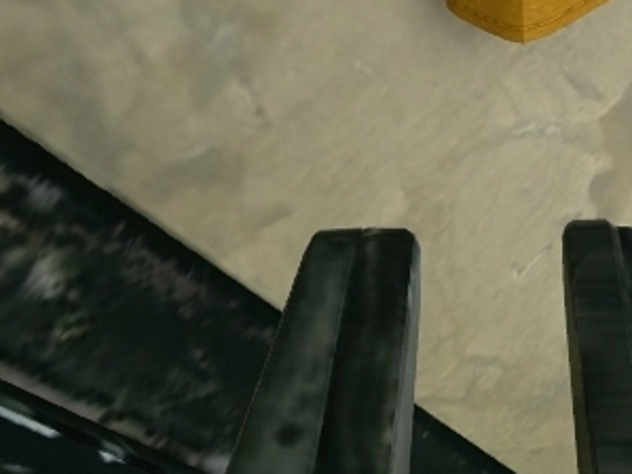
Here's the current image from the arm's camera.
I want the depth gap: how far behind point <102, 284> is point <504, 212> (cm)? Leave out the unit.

4.7

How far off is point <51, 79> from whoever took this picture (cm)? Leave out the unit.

18.9

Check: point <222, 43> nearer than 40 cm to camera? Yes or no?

yes

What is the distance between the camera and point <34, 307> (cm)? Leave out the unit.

22.0

